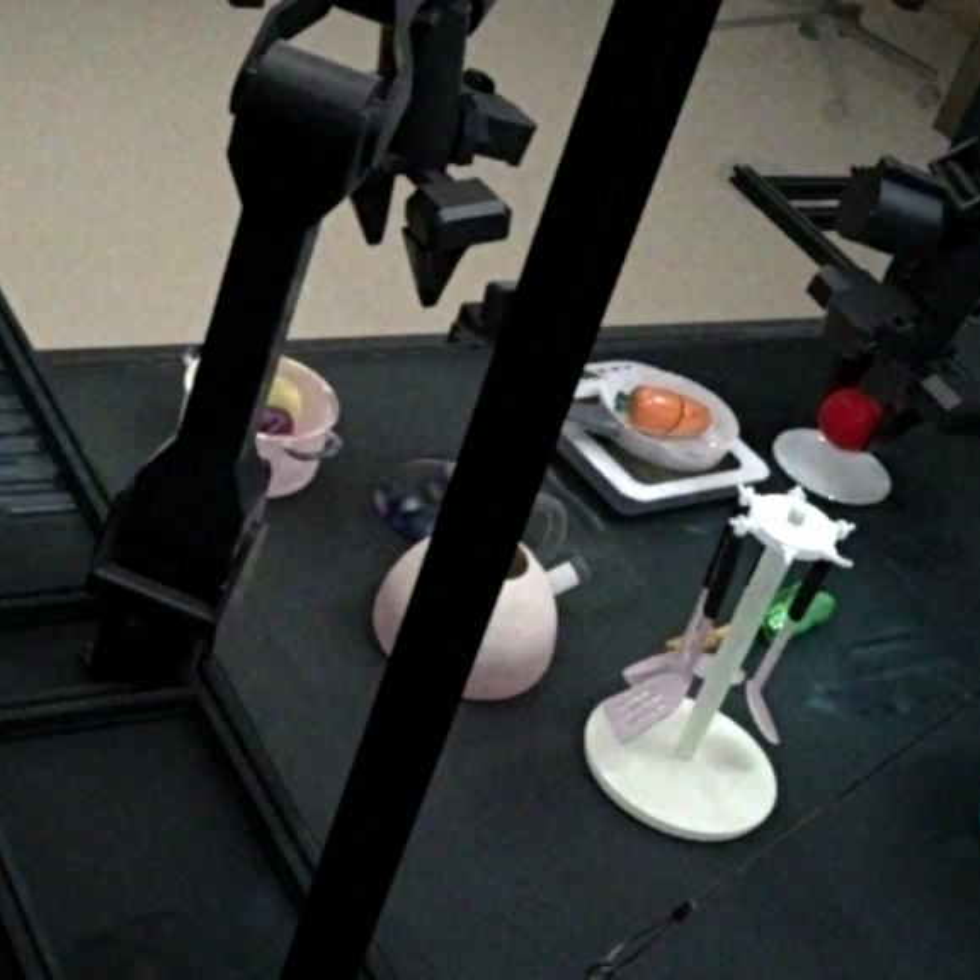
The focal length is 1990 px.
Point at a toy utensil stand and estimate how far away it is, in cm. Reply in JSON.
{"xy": [698, 759], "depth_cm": 127.3}
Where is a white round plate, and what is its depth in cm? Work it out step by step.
Pixel: (807, 455)
Edges: (775, 442), (887, 494)
Apparent size = sqrt((887 - 775)^2 + (494 - 442)^2) = 123 px
True size: about 9.9 cm
Depth = focal length * true size / apparent size = 1990 * 9.9 / 123 = 160.2 cm
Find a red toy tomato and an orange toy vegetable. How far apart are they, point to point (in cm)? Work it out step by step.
Red toy tomato: at (844, 414), depth: about 157.3 cm
Orange toy vegetable: at (659, 417), depth: about 151.9 cm
Difference in the image plane: about 15.4 cm
Depth difference = 157.3 - 151.9 = 5.4 cm
Total distance = sqrt(difference in the image plane^2 + depth difference^2) = sqrt(15.4^2 + 5.4^2) = 16.3 cm
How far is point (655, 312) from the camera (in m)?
3.444
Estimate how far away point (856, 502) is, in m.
1.584
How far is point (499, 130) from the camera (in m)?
1.330
